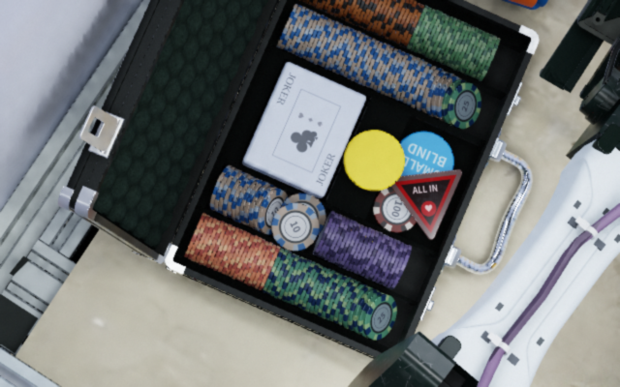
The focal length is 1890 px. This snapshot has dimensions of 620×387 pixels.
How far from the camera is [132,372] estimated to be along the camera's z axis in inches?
60.54

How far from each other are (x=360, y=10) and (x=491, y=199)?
0.636ft

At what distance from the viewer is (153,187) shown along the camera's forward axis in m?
1.432

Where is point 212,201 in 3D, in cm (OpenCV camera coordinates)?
(-7.8, 0.7, 151.9)

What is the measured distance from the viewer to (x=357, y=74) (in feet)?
5.053

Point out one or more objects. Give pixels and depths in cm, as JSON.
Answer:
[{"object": "yellow round button", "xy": [381, 160], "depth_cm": 153.9}, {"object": "white card deck", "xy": [321, 114], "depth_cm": 153.5}]

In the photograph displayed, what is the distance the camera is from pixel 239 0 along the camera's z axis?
57.79 inches

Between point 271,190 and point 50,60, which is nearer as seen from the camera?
point 50,60

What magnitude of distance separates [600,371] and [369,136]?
0.276 metres

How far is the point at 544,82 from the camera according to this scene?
5.222ft

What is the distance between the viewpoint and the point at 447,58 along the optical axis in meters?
1.550

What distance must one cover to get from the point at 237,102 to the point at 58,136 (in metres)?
0.163

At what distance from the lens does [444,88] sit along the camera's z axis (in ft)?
5.070

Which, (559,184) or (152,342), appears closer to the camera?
(559,184)

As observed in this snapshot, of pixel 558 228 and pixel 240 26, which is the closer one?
pixel 558 228

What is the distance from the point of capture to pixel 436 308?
61.68 inches

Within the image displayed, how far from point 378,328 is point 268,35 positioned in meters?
0.255

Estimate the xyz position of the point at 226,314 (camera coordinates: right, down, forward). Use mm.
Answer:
(-69, 100, 1549)
